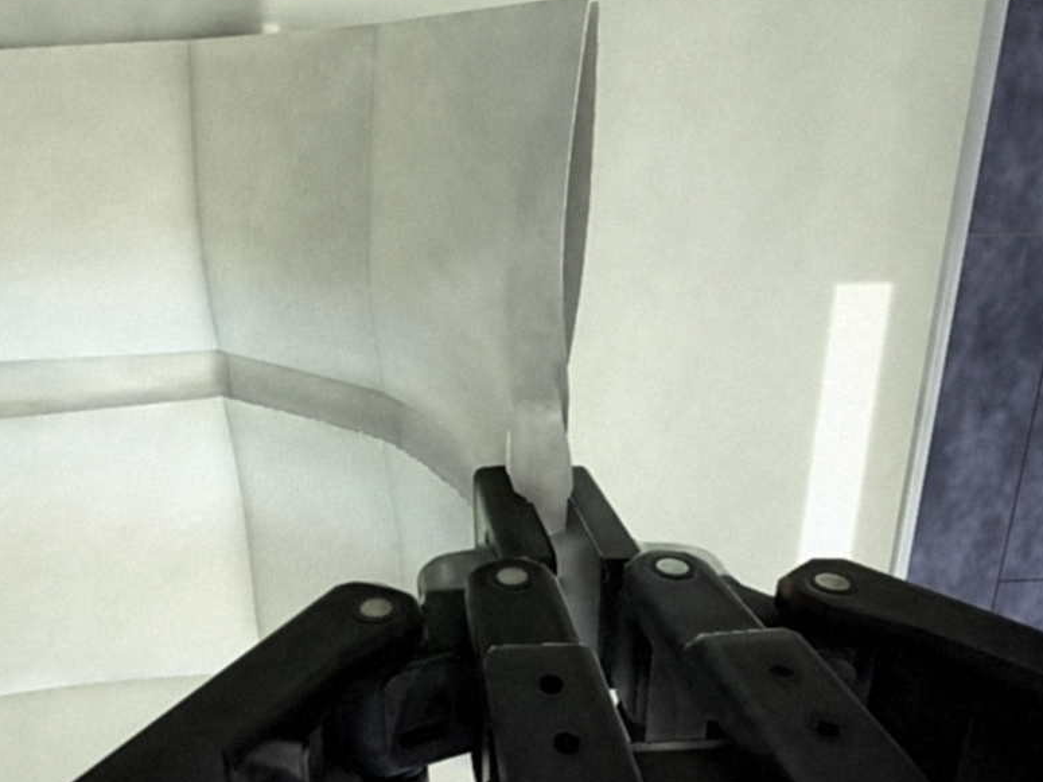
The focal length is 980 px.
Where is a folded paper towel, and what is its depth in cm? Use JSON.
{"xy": [146, 430], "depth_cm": 25.7}
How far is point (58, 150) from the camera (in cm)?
23.3
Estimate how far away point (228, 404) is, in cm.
25.3
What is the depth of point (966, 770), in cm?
11.1
